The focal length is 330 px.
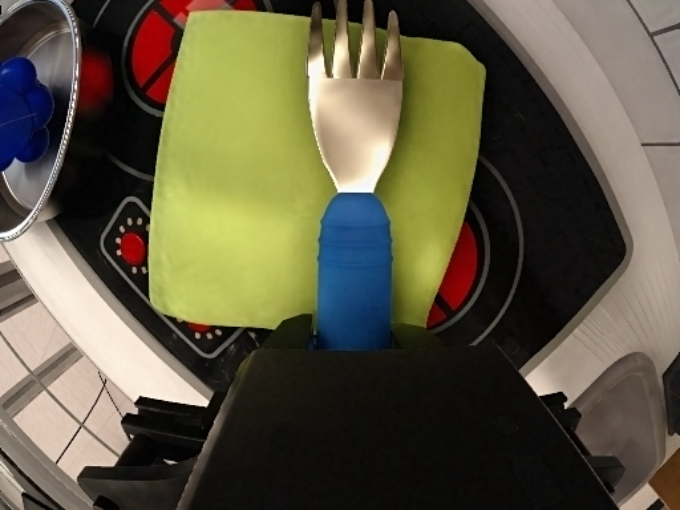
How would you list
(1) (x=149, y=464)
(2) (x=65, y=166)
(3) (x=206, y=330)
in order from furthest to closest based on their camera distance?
(3) (x=206, y=330) → (2) (x=65, y=166) → (1) (x=149, y=464)

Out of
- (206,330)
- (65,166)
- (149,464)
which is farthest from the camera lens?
(206,330)

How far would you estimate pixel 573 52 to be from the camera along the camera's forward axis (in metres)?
0.10

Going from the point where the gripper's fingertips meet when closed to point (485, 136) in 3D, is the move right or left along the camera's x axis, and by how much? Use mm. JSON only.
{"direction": "right", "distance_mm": 47}

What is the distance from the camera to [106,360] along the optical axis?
4.93 inches

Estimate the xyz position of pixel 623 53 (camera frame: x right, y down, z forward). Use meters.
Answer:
(0.114, -0.081, 0.079)

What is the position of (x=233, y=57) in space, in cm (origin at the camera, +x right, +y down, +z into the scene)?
(-3.3, -6.1, 8.5)

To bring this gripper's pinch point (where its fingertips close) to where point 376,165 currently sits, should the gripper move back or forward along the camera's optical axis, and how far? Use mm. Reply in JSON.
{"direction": "back", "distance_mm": 17}

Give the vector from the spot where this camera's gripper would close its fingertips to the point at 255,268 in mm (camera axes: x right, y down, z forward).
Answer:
(-30, -24, 1)

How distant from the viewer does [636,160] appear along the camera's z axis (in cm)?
10.6

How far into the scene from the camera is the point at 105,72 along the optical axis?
83 millimetres

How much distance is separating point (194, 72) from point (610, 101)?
0.17m

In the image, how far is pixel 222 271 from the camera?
0.330ft

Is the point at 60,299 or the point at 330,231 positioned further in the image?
the point at 60,299

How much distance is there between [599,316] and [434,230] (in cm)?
10.8

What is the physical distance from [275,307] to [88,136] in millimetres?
89

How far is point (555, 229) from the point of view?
0.11 m

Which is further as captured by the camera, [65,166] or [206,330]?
[206,330]

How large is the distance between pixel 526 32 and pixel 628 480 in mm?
403

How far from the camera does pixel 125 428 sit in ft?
0.17

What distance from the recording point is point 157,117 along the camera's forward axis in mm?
97

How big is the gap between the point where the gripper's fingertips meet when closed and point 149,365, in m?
0.10

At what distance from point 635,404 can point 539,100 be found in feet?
0.78

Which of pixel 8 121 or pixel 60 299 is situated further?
pixel 60 299

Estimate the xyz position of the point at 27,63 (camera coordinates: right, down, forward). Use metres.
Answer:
(-0.110, -0.067, 0.063)

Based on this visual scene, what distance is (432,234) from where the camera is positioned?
3.92 inches

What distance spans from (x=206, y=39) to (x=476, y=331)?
0.467 ft
